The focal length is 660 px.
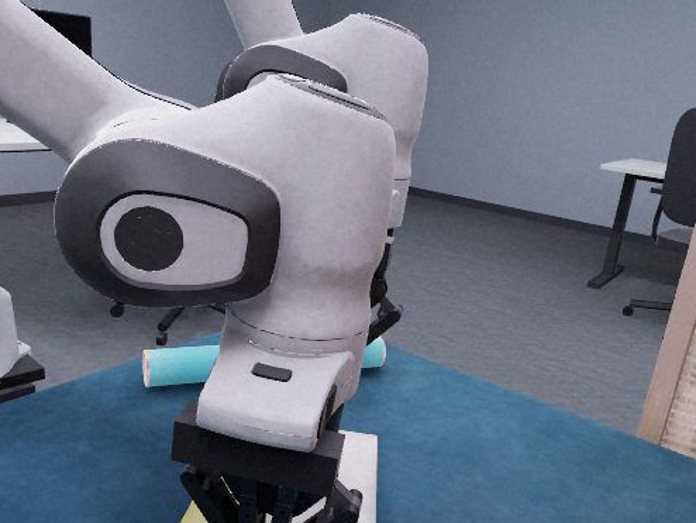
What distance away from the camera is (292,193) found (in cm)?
33.7

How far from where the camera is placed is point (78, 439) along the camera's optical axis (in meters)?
0.631

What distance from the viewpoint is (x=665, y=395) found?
0.767m

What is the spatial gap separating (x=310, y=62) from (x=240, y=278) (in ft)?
0.973

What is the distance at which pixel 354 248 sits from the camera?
1.157 feet

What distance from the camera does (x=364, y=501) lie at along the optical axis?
1.884 ft

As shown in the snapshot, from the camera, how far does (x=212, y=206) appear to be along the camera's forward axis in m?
0.316

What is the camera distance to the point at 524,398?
0.816 m

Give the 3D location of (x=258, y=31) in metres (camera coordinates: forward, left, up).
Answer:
(0.677, 0.090, 0.229)

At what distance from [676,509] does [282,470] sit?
46.1cm

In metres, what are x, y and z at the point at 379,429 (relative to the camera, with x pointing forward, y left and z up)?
(0.707, -0.034, -0.184)

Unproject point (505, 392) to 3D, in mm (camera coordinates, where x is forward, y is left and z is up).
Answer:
(826, -198, -168)

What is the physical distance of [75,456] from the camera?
1.979 ft

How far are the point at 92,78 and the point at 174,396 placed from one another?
0.418 meters

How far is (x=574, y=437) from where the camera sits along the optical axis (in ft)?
2.402

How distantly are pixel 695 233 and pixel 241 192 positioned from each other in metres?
0.593
